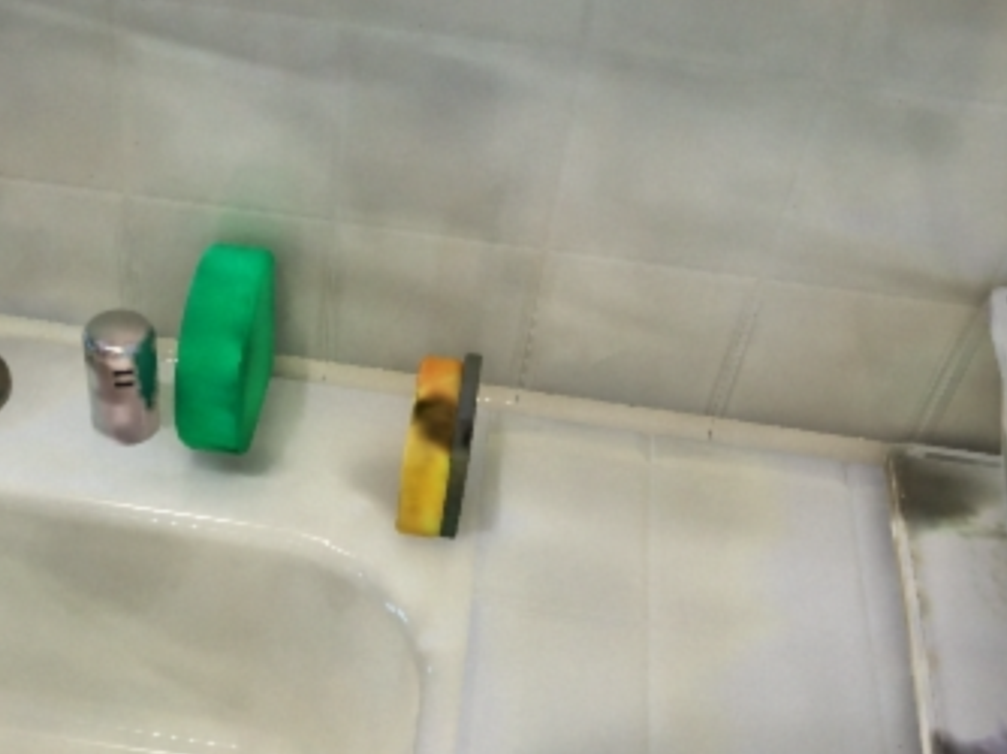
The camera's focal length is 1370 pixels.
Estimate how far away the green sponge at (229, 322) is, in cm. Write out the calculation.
Real size ≈ 10.9 cm
Opposite edges: (212, 451), (241, 244)
Size in pixels = √((241 − 212)² + (451 − 244)²) = 209 px
Depth = focal length × real size ÷ size in pixels = 1370 × 10.9 ÷ 209 = 71.4 cm
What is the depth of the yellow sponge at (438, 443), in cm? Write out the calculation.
Real size ≈ 9.4 cm
Opposite edges: (423, 536), (452, 359)
Size in pixels = √((452 − 423)² + (536 − 359)²) = 179 px
Depth = focal length × real size ÷ size in pixels = 1370 × 9.4 ÷ 179 = 71.9 cm
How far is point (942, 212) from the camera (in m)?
0.659
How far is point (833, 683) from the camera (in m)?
0.666
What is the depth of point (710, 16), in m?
0.606
